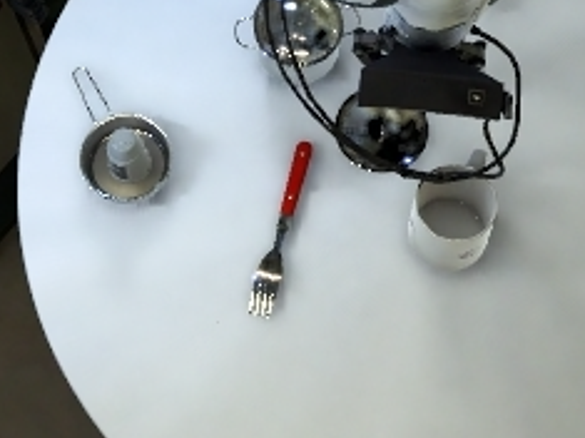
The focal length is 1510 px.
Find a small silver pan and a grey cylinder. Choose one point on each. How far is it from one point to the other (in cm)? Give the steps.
Small silver pan: pixel (93, 172), depth ≈ 161.7 cm
Grey cylinder: pixel (123, 145), depth ≈ 154.8 cm
Offset across the image ≈ 4.8 cm
Depth offset = 161.7 - 154.8 = 6.9 cm
Distance = sqrt(offset across the image^2 + depth offset^2) = sqrt(4.8^2 + 6.9^2) = 8.4 cm
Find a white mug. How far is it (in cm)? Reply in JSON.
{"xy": [464, 227], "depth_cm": 156.4}
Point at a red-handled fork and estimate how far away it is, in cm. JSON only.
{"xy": [297, 177], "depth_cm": 158.8}
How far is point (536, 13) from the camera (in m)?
1.664
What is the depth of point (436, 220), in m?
1.569
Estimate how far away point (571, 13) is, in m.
1.661
